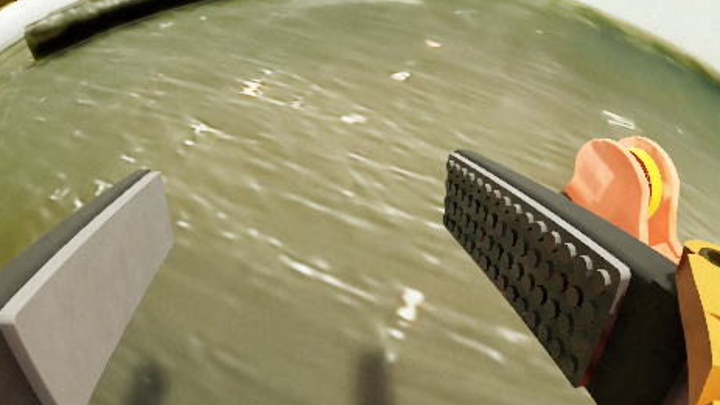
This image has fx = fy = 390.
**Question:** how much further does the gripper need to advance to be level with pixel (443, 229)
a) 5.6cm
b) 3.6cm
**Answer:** a

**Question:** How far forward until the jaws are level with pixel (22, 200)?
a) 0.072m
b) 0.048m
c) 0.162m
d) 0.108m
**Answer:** d

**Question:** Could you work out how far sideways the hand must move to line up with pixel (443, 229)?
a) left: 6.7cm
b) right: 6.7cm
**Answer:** b

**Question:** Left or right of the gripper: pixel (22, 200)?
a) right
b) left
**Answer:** b

